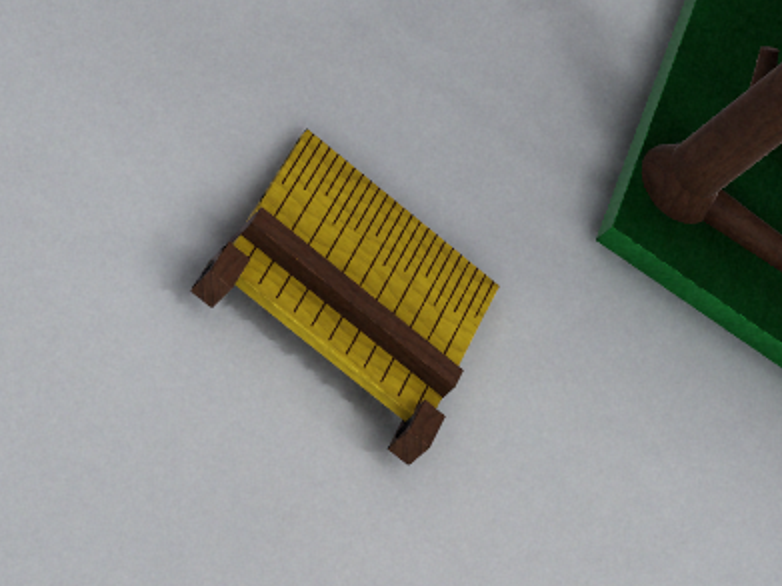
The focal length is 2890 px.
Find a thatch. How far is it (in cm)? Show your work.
Location: (395, 279)
Edges: (252, 212), (459, 378)
Span in the image = sqrt((459 - 252)^2 + (378 - 212)^2) = 265 px
True span ≈ 9.6 cm
Distance = focal length * true span / span in the image = 2890 * 9.6 / 265 = 104.7 cm
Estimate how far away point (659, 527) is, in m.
1.08
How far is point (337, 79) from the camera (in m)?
1.10
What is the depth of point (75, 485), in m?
0.97
